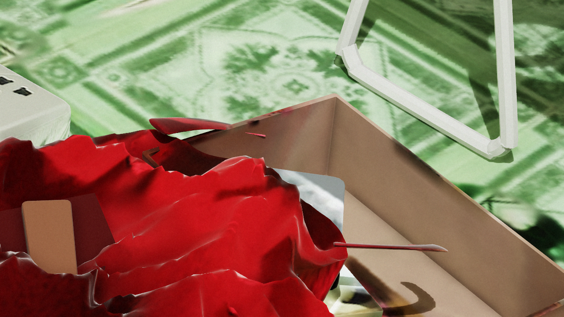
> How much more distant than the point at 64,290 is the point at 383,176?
The gap is 0.25m.
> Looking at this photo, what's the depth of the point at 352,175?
About 1.42m from the camera.
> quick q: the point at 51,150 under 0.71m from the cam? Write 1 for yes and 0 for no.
0
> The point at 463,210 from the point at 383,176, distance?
That's roughly 0.09m.
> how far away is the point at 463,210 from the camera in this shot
About 1.33m.
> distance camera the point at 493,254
Looks like 1.32m.
